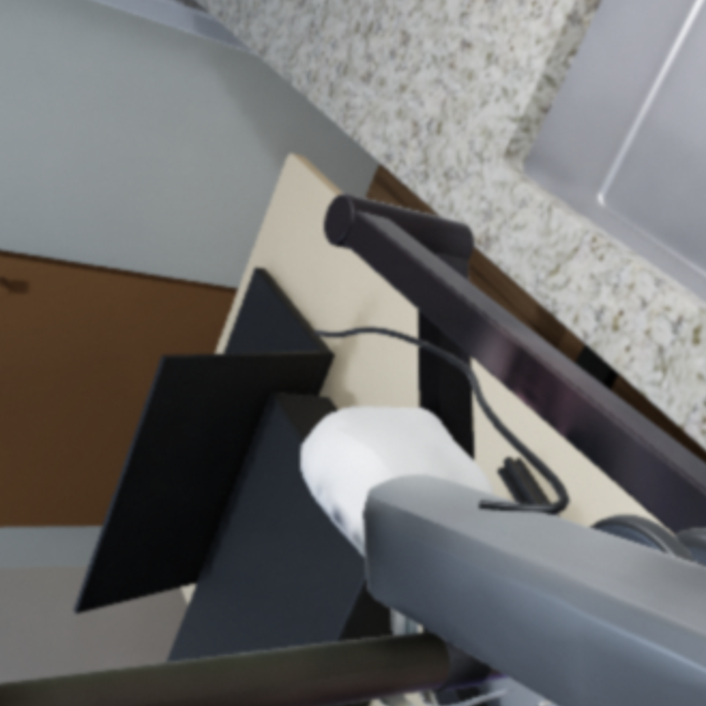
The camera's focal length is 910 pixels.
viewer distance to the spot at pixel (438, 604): 25 cm
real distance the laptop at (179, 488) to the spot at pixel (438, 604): 94 cm
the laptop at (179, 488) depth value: 115 cm
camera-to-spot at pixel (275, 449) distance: 113 cm
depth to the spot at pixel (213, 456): 116 cm
